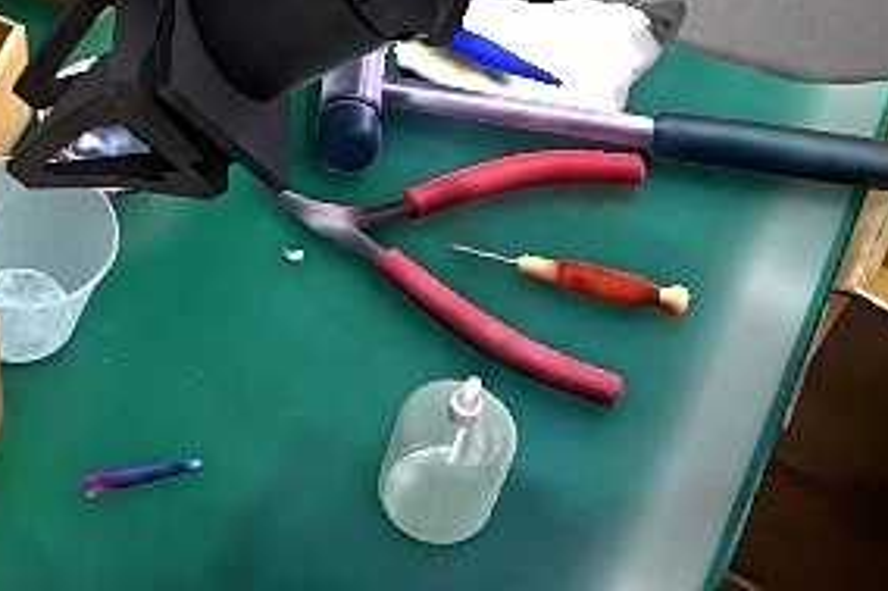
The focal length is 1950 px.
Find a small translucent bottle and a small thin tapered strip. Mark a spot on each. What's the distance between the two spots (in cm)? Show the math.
Small translucent bottle: at (426, 451), depth ≈ 71.7 cm
Small thin tapered strip: at (95, 486), depth ≈ 74.9 cm
Offset in the image plane ≈ 12.6 cm
Depth offset = 74.9 − 71.7 = 3.2 cm
Straight-line distance = √(offset in the image plane² + depth offset²) = √(12.6² + 3.2²) = 13.0 cm
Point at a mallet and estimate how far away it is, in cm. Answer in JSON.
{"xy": [733, 145], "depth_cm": 88.2}
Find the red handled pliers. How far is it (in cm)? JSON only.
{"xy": [520, 354], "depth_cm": 79.9}
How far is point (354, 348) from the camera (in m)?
0.809
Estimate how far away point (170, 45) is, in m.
0.639
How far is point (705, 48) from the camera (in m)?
0.624
